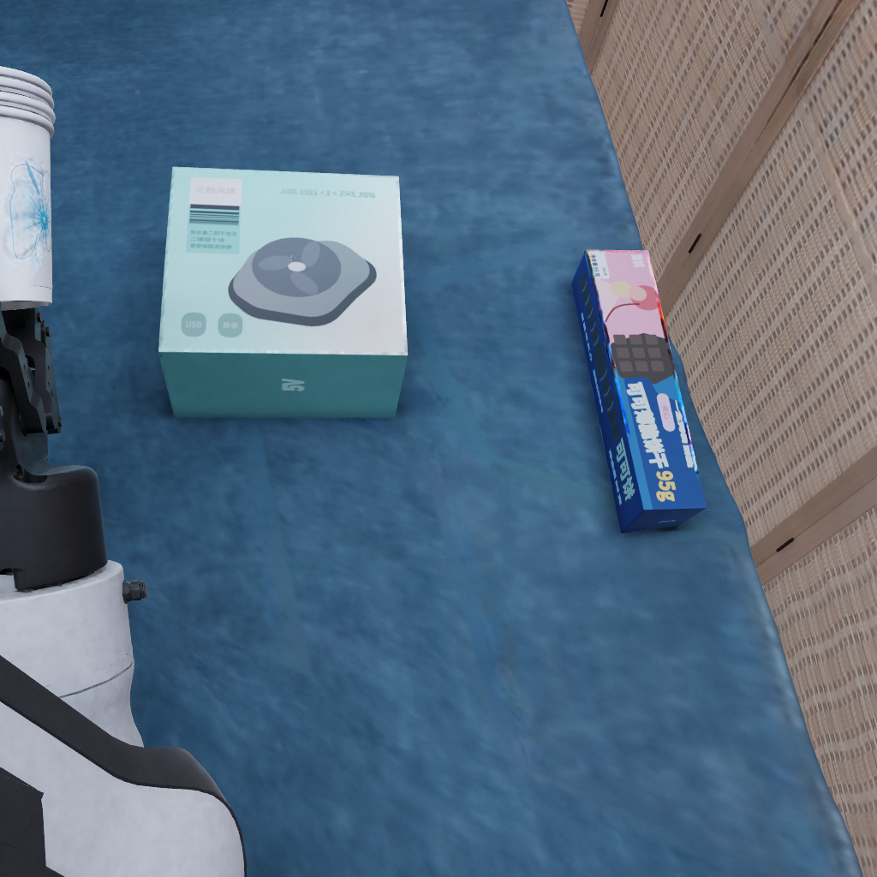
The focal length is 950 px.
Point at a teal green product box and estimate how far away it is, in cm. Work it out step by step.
Location: (290, 339)
Endpoints: (283, 171), (283, 417)
Apparent size = 417 - 171 = 246 px
True size ≈ 18.3 cm
Distance from the camera = focal length · true size / apparent size = 950 · 18.3 / 246 = 70.7 cm
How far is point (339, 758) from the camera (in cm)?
61.6
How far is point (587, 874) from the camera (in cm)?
60.5
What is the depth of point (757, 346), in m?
1.34
